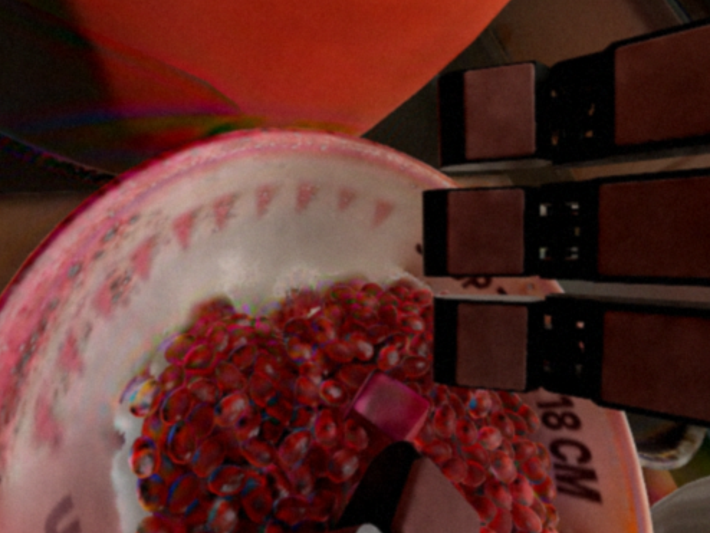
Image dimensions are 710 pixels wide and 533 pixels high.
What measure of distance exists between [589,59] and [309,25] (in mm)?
75

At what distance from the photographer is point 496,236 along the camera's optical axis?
128 mm

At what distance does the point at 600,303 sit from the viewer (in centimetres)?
12.3

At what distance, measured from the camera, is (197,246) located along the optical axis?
137 mm

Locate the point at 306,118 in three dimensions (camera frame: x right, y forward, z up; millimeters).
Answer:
(-15, 146, 47)

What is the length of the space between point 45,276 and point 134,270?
3.0cm

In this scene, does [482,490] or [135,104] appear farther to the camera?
[482,490]

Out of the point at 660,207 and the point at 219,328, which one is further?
the point at 219,328

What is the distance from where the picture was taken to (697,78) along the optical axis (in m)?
0.104

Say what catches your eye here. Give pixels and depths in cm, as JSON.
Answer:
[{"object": "magenta fruit chunk", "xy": [380, 408], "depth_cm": 12.9}]

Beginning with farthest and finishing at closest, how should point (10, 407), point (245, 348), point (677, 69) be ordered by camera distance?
point (245, 348) > point (677, 69) > point (10, 407)

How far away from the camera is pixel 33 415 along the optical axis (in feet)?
0.288

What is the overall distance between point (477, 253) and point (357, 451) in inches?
2.55

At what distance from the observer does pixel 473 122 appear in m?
0.125

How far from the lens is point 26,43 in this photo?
106mm

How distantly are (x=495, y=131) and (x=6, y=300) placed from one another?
117 mm

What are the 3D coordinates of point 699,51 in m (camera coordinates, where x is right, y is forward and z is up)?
(0.077, 0.104, 0.048)

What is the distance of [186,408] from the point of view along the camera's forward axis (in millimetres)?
118
